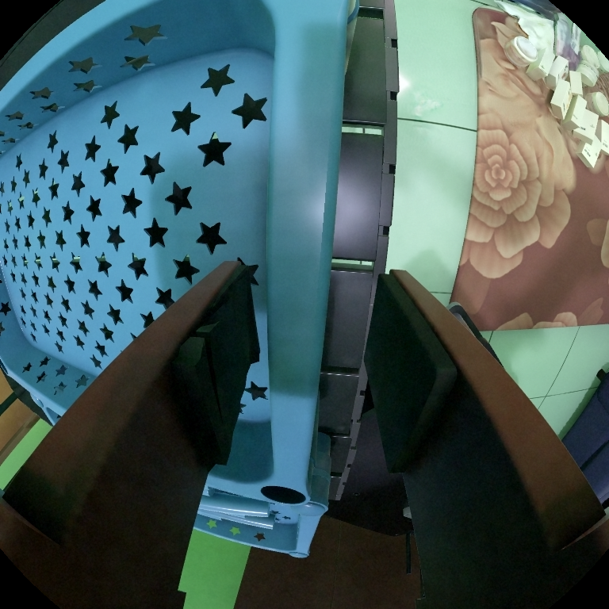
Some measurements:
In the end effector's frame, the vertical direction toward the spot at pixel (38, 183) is up.
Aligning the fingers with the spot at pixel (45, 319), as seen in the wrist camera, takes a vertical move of 1.3 inches down.
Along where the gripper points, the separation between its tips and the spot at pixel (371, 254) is 2.1 inches.
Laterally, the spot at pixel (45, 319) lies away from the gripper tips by 7.3 inches left.
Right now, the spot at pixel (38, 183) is 6.3 inches from the gripper tips.
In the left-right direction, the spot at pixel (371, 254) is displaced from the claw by 1.0 inches right.
